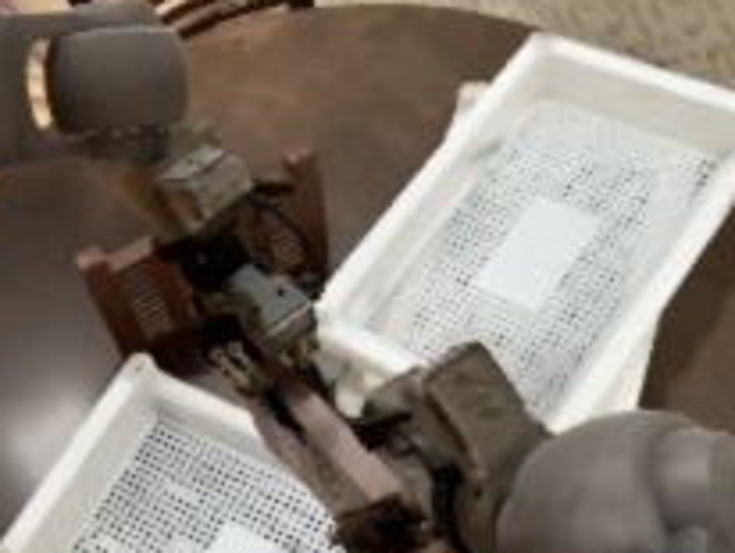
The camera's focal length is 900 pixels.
Q1. Is point [668, 258] nearer the camera than point [237, 280], or is it the reverse? Use a full sentence.
A1. Out of point [668, 258] and point [237, 280], closest to the camera is point [237, 280].

Q2. Point [672, 440] and point [158, 130]: distance? Use cm. No need to be exact. Use a full sentence.
A2. A straight line from point [672, 440] to point [158, 130] would be 36 cm long.

Q3. If you measured from the camera, would point [158, 130] or point [533, 426] be closer? Use a full sentence.
A3. Of point [158, 130] and point [533, 426], the shallower in depth is point [533, 426].

